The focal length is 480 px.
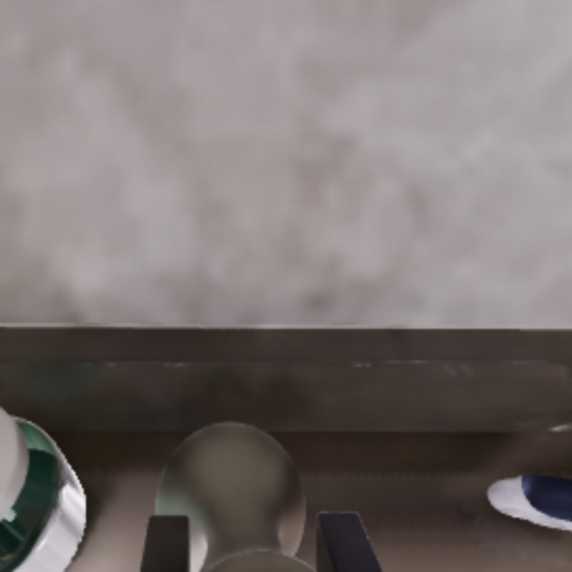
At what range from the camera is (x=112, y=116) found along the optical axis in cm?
14.5

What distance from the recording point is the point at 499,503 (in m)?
0.31

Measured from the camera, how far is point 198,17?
12.3 cm

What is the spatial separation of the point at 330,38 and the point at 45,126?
0.312 feet

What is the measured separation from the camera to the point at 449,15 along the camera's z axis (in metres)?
0.13

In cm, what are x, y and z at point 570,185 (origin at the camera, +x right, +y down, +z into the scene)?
(10.4, -4.0, 19.5)

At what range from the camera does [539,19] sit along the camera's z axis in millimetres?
138

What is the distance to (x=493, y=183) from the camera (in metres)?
0.19

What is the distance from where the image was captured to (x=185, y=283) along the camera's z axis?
0.23 metres

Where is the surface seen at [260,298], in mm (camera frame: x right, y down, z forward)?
(-15, 4, 241)

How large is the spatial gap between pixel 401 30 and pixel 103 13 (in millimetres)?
83

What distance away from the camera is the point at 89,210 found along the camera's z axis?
0.18 metres

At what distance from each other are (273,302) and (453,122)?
0.394 ft

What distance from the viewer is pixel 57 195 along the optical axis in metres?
0.17

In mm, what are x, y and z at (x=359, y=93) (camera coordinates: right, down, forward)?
(21, -62, 150)
